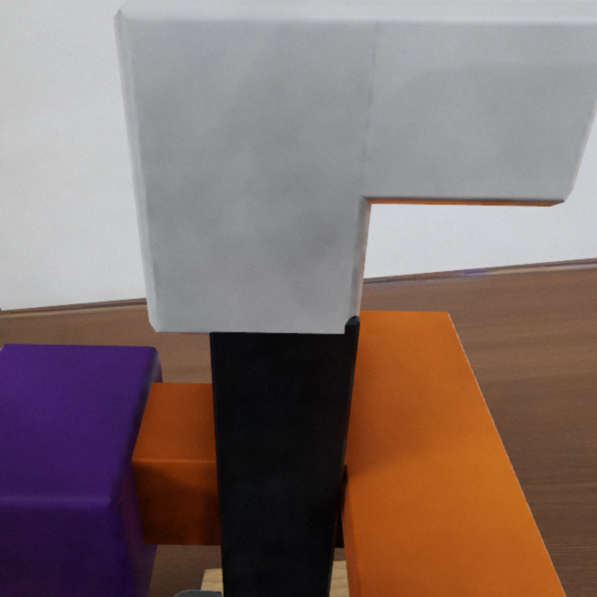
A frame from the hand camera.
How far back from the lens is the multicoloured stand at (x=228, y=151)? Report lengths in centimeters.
3.3

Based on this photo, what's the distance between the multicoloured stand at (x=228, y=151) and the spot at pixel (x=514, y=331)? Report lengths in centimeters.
45.0

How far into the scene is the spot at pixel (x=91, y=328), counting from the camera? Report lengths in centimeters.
50.7

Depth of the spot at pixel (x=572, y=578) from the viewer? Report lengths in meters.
0.285

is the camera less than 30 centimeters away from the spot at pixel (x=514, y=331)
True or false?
False.

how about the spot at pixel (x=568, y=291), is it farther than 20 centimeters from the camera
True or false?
True.

